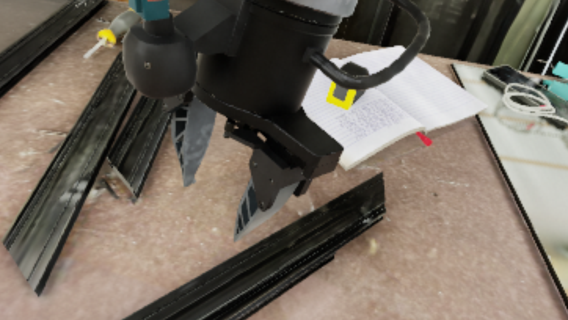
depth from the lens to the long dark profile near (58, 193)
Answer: approximately 365 mm
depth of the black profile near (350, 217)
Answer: approximately 368 mm
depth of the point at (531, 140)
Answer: approximately 538 mm
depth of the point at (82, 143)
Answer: approximately 415 mm
